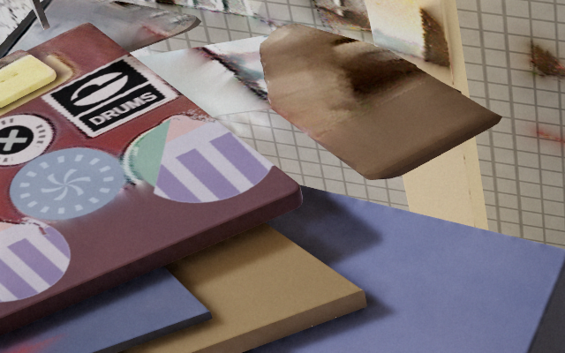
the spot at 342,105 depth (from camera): 1.38m
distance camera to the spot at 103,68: 1.41m
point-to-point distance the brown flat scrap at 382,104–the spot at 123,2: 0.24m
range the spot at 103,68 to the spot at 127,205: 0.14m
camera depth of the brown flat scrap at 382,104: 1.38m
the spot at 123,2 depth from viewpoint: 1.49m
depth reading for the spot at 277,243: 1.32m
